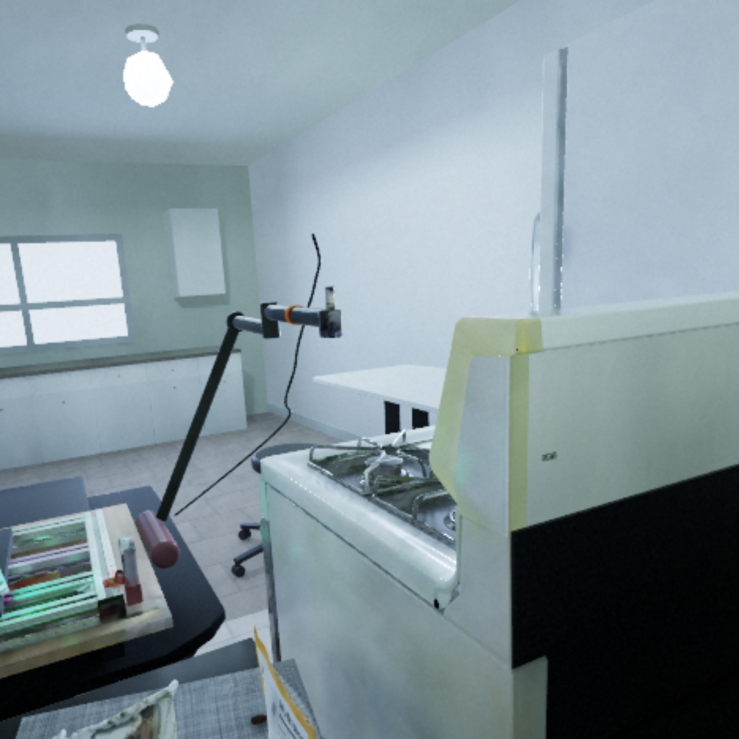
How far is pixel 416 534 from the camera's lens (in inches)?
28.38

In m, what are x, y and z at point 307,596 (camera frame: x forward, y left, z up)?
(0.899, 0.104, -0.373)

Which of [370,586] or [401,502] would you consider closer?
[370,586]

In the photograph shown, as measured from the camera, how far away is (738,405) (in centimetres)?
64.4

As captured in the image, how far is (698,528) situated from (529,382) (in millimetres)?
297

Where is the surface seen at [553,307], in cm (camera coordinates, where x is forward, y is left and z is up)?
(145.1, -42.8, 13.7)

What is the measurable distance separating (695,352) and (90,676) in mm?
989

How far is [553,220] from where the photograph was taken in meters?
1.43

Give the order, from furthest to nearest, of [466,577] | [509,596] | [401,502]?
[401,502] → [466,577] → [509,596]

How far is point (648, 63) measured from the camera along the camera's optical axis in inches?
47.71

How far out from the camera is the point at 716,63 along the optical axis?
3.649 feet

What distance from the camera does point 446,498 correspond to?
0.90 m

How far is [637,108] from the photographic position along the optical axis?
123.7 centimetres

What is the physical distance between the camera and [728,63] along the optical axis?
1.10 meters

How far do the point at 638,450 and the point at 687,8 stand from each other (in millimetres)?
959

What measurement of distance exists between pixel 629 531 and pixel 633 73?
1016 millimetres

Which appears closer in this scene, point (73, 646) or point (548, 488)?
point (548, 488)

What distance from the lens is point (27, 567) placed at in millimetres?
939

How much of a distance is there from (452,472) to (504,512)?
0.228ft

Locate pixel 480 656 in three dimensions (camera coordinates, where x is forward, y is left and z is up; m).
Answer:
(0.538, -0.103, -0.275)

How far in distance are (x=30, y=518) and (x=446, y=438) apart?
126.3cm

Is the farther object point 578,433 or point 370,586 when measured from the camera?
point 370,586

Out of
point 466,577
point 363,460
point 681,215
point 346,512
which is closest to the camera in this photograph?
point 466,577
